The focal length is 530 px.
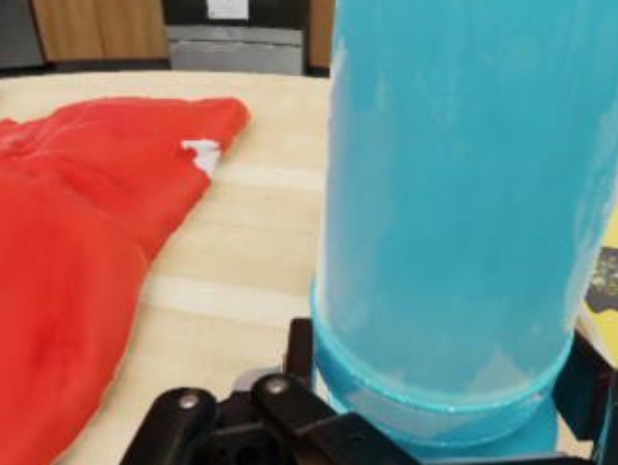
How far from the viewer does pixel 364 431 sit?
8.5 cm

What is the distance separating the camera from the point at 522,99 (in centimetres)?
7.0

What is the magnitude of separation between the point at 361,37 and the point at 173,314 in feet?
0.867

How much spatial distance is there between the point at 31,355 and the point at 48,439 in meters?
0.056

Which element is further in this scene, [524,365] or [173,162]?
[173,162]

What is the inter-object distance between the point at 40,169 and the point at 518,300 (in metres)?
0.375

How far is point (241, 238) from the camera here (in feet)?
1.198

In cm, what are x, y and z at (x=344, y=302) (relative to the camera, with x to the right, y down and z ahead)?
(0.8, 1.5, 11.4)

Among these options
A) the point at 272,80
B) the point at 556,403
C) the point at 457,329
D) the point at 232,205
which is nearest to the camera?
the point at 457,329

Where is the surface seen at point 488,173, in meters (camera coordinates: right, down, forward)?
(0.027, -0.010, 0.078)

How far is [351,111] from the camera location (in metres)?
0.090

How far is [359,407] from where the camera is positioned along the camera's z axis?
0.413ft

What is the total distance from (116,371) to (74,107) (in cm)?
30.2

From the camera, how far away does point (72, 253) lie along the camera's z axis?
312mm

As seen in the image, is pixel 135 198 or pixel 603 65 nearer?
pixel 603 65

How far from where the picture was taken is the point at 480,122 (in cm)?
7.4

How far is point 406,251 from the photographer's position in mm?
93
